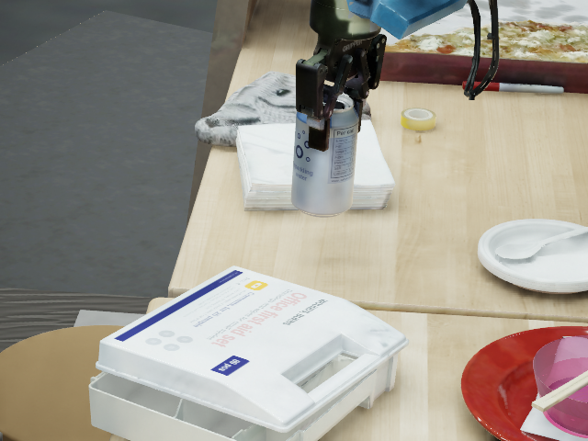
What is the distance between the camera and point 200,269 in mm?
1952

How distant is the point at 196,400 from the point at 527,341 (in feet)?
1.226

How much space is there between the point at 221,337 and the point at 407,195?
535 mm

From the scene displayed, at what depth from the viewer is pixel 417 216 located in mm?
2092

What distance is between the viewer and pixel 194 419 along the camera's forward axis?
5.366 feet

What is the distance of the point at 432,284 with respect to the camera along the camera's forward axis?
6.373ft

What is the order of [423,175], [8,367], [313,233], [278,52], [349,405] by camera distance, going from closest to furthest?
[349,405] < [313,233] < [423,175] < [8,367] < [278,52]

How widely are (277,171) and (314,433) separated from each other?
0.545 metres

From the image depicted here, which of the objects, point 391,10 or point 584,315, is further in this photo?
point 584,315

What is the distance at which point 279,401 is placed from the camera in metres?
1.582

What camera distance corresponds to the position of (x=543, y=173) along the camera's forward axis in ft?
7.265

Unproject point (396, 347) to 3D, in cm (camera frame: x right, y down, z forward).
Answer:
(9.7, 12.1, 172.2)

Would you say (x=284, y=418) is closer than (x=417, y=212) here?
Yes

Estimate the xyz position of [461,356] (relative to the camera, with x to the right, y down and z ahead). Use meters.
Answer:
(0.167, 0.136, 1.806)

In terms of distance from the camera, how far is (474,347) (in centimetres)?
182.4

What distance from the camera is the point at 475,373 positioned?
68.18 inches

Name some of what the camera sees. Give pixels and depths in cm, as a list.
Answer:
- silver drink can [325,195]: 190.7 cm
- chopsticks [562,391]: 164.1 cm

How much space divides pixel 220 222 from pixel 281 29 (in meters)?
0.644
